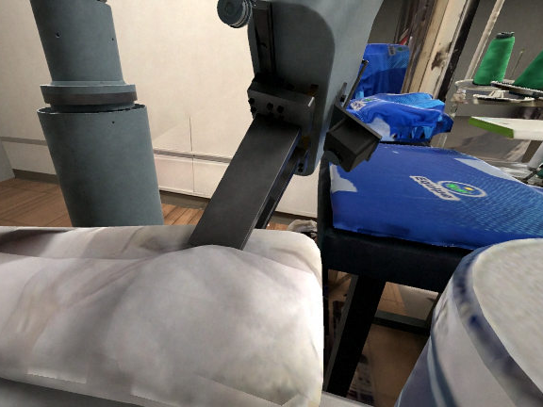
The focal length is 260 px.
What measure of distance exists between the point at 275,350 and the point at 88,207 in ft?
1.35

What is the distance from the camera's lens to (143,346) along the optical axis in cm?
9.9

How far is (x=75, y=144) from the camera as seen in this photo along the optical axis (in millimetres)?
338

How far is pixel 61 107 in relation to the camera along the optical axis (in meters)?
0.33

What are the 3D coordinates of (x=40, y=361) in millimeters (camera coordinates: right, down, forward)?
(-112, 76, 110)

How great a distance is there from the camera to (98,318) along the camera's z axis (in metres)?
0.11

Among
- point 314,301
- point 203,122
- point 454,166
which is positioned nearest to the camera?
point 314,301

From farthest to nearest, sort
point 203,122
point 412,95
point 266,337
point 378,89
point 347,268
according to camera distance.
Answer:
point 203,122, point 378,89, point 412,95, point 347,268, point 266,337

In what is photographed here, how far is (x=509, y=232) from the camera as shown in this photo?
0.31m

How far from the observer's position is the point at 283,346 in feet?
0.34

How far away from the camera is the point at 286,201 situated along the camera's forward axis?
1.77 m

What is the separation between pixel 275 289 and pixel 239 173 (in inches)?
2.63

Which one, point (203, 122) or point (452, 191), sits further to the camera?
point (203, 122)

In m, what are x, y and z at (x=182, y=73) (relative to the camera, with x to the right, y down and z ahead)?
(-0.556, -0.799, 1.535)

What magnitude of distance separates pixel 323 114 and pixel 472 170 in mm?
463

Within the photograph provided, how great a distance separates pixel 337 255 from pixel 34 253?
29.1 centimetres

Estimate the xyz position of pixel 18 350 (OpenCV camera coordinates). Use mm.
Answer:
(-131, 77, 117)

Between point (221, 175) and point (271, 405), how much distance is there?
1.76 meters

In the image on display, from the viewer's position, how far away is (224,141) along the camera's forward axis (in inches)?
66.04

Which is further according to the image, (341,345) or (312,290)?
(341,345)

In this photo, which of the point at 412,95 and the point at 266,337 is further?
the point at 412,95

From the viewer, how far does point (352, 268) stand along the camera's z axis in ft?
1.05

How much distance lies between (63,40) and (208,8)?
1.35 meters
